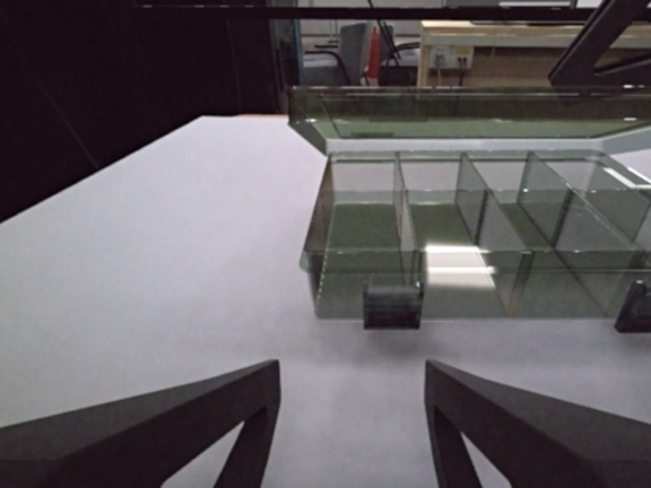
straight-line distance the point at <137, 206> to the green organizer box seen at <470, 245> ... 25.1 centimetres
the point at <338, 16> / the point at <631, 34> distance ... 114.6 centimetres
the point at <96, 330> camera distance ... 18.6 centimetres
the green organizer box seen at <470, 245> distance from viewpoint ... 21.4 centimetres
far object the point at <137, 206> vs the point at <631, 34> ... the point at <631, 34>
